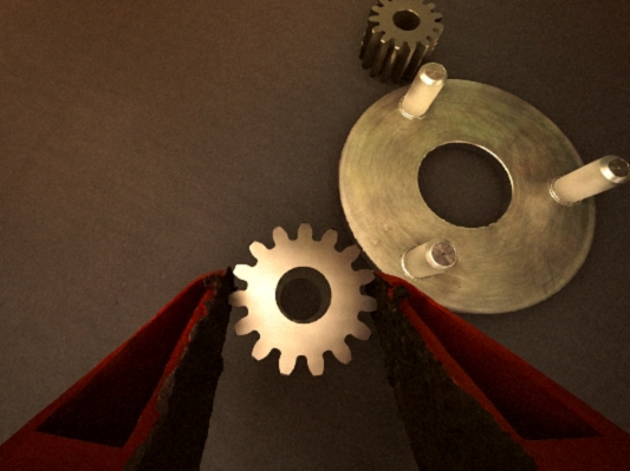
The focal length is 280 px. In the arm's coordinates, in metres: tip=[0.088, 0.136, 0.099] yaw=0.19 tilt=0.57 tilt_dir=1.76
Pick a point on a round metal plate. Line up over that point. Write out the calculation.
Round metal plate: pixel (397, 123)
Where the gripper would land: (297, 297)
Error right in the image ≈ 0.059 m
Error up in the image ≈ 0.099 m
Image right, in the arm's axes = (cos(yaw), sin(yaw)) = (cos(0.19), sin(0.19)) = (0.982, 0.189)
Image up, in the arm's axes = (-sin(yaw), cos(yaw)) = (-0.189, 0.982)
Move = error right · image right + error up · image up = 0.059 · (0.982, 0.189) + 0.099 · (-0.189, 0.982) = (0.039, 0.108) m
Goal = tip + move = (0.088, 0.136) + (0.039, 0.108) = (0.127, 0.244) m
Distance to move = √(0.039² + 0.108²) = 0.115 m
Lined up to begin with (within 0.02 m)? 0.115 ≥ 0.02, so no
